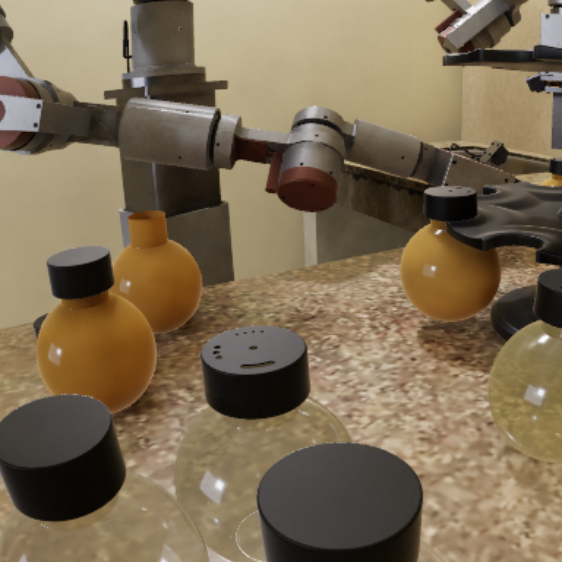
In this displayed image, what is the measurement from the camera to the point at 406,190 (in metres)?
1.098

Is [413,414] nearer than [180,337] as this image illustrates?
Yes

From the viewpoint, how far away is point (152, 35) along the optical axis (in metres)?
0.768

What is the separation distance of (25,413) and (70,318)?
162 mm

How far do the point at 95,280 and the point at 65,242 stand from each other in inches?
43.36

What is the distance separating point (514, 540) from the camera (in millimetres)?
223

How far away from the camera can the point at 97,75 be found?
4.071 ft

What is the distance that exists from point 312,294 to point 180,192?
39.3 centimetres

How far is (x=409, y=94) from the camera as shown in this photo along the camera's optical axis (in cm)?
160.7

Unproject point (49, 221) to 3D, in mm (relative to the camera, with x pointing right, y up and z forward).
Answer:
(-576, 142, 1301)

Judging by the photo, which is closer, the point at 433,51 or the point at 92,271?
the point at 92,271

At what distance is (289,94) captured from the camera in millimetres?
1457

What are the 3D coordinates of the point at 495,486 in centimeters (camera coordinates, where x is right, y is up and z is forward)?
(10.8, -10.8, 26.0)

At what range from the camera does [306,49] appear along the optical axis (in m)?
1.434

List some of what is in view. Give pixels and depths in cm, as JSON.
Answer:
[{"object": "orange spice jar", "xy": [107, 330], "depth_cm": 32.5}]

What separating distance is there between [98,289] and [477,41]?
0.808 metres

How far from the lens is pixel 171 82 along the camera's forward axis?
782mm
